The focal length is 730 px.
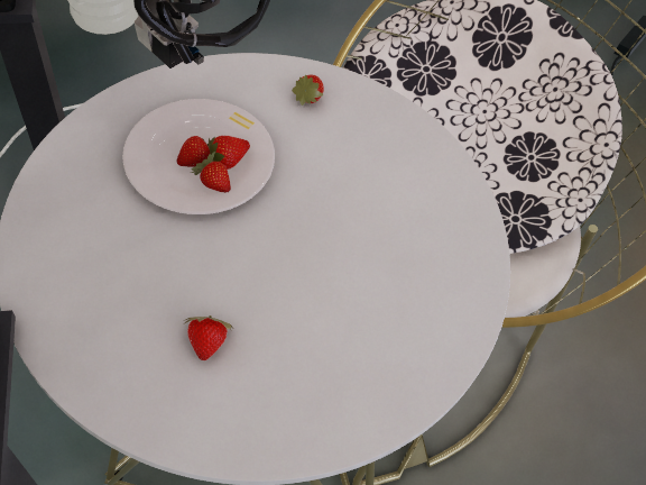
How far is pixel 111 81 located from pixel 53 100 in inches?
28.75

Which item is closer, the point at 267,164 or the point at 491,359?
the point at 267,164

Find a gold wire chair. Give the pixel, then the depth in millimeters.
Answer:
(417,458), 1301 millimeters

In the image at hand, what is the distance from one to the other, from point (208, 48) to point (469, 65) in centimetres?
96.7

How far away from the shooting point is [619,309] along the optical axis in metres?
1.55

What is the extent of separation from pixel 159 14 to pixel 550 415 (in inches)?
43.84

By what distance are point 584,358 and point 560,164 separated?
59.8 cm

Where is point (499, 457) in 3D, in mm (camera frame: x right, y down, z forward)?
(322, 391, 1341)

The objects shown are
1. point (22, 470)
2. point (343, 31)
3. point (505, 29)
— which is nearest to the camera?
point (22, 470)

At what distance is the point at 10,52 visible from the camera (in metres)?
0.99

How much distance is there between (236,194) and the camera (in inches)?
29.19

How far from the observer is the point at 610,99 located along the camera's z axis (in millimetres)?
1008

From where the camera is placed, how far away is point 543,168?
102.9 cm

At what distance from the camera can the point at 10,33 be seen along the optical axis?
0.97 m

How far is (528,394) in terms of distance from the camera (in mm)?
1418

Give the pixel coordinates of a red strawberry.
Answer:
(214, 332)

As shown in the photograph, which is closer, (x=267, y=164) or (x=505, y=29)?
(x=267, y=164)

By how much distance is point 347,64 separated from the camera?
110.7cm

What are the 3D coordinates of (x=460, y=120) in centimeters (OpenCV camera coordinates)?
(20.0, -17.7, 107.2)
